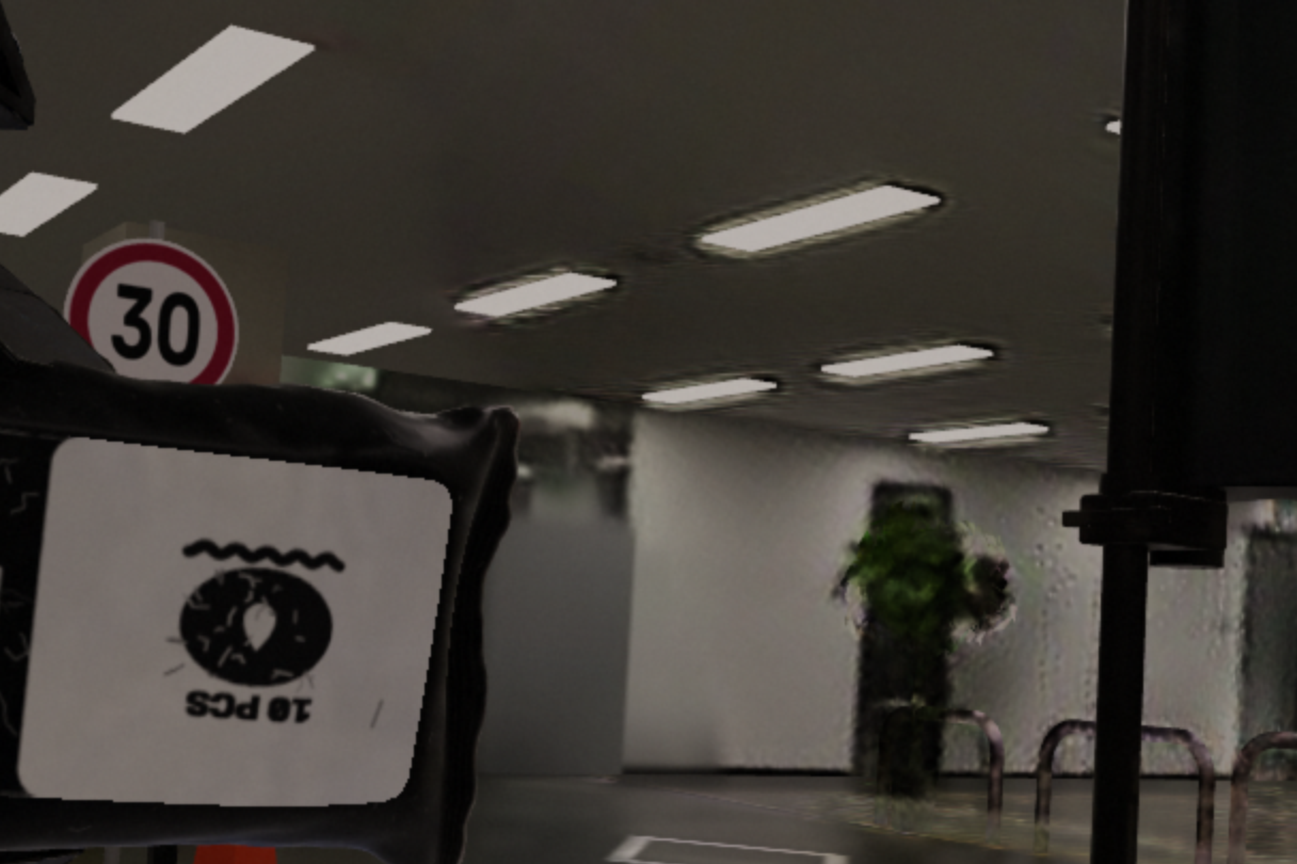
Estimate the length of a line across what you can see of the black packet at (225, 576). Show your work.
Real size ≈ 7.3 cm
Edges: (204, 844), (241, 384)
Apparent size = √((241 − 204)² + (844 − 384)²) = 461 px
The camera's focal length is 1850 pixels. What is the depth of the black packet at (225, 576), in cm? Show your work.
Distance = focal length × real size ÷ apparent size = 1850 × 7.3 ÷ 461 = 29.3 cm
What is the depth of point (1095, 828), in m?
2.052
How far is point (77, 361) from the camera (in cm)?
29.4
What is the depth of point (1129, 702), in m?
2.035
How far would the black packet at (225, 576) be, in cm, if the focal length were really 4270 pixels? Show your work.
Distance = focal length × real size ÷ apparent size = 4270 × 7.3 ÷ 461 = 67.6 cm
